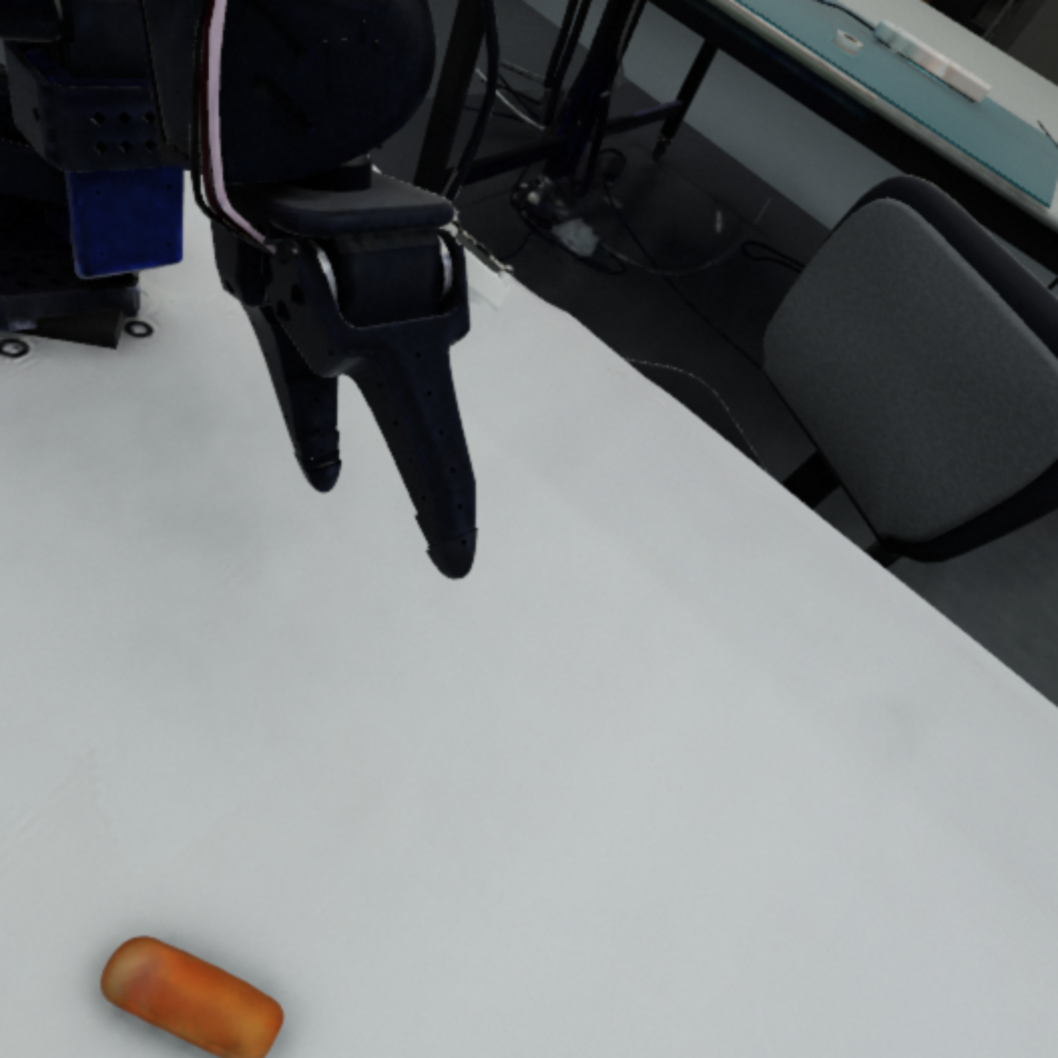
would the chair be more than 0.8m across
Answer yes or no.
Answer: no
What's the as-the-crow-flies distance from the white power strip near [906, 41] to the chair near [892, 418]? Answer in a sentence.
Answer: The actual distance between the white power strip near [906, 41] and the chair near [892, 418] is close to 0.98m.
Need to know the nearer one: the chair or the white power strip near [906, 41]. Answer in a sentence.
Answer: Of the chair and the white power strip near [906, 41], the lower depth value goes to the chair.
